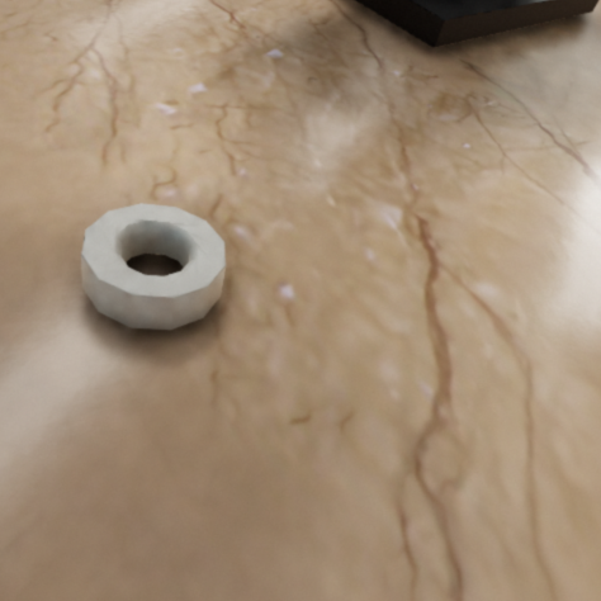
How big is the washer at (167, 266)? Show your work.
True size ≈ 3.0 cm
Opposite edges: (81, 262), (225, 270)
Apparent size = √((225 - 81)² + (270 - 262)²) = 144 px
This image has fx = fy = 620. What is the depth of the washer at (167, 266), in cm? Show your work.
Depth = focal length · true size / apparent size = 620 · 3.0 / 144 = 12.9 cm
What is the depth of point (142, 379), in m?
0.12
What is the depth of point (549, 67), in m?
0.29
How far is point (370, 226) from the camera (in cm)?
17.4
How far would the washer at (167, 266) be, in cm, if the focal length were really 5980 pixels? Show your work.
Depth = focal length · true size / apparent size = 5980 · 3.0 / 144 = 124.6 cm
